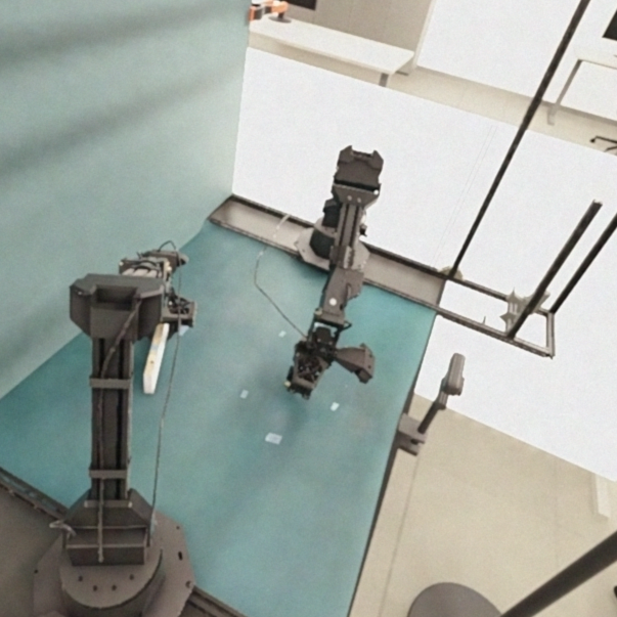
How distant is the wooden board near (157,342) from pixel (307,235)?
[1] 34.8 cm [2] 58.4 cm

[2] 58.4 cm

Please identify which of the wooden board near (157,342) and pixel (46,156) is nearest the camera.
[1] the wooden board near (157,342) [2] pixel (46,156)

[2] pixel (46,156)

Who's farther from the camera here, pixel (108,507) or pixel (191,559)?
[1] pixel (191,559) [2] pixel (108,507)

[1] pixel (191,559)

What depth would a depth sensor at the camera report for pixel (224,208)?
[1] 149.5 cm [2] 517.9 cm [3] 278.2 cm

[1] 149.5 cm

From this vantage point, how far off is pixel (307,235)?
[1] 76.3 cm [2] 250.6 cm [3] 138.2 cm

[3] 138.2 cm

What depth does the camera see pixel (532,298) at?
[1] 214.2 cm [2] 116.9 cm

[2] 116.9 cm

